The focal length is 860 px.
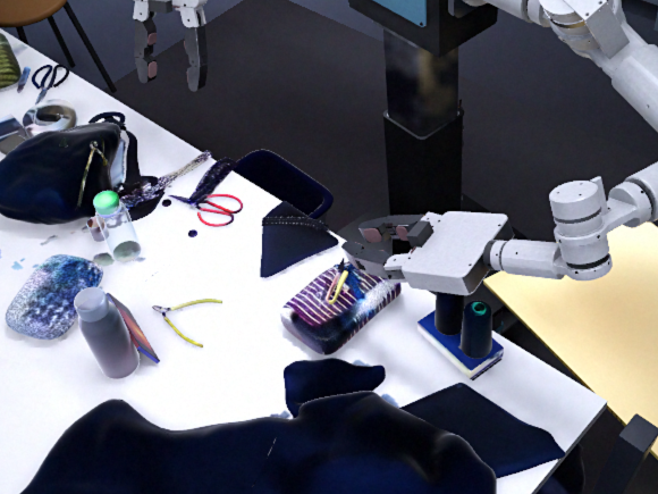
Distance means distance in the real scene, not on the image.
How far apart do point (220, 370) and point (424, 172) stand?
73.2 cm

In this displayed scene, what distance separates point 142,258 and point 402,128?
66.5 cm

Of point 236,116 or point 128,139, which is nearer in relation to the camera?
point 128,139

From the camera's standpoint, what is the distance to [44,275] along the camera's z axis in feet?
5.854

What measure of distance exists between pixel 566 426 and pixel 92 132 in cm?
120.2

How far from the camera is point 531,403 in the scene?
1.518 meters

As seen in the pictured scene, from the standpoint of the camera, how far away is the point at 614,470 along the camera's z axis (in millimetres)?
1579

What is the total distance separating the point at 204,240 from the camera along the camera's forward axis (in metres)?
1.870

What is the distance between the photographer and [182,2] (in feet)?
5.460

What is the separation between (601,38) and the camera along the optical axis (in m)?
1.428

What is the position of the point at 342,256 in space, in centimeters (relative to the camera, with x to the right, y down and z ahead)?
(2.7, 1.9, 179.8)

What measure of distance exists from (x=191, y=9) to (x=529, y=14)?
636 mm

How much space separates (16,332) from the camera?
172.2cm

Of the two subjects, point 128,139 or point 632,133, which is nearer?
point 128,139

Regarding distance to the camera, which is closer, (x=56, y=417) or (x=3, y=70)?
(x=56, y=417)

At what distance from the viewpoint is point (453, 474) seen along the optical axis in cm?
137.9

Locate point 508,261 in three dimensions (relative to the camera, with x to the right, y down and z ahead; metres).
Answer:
(0.270, 0.022, 1.298)
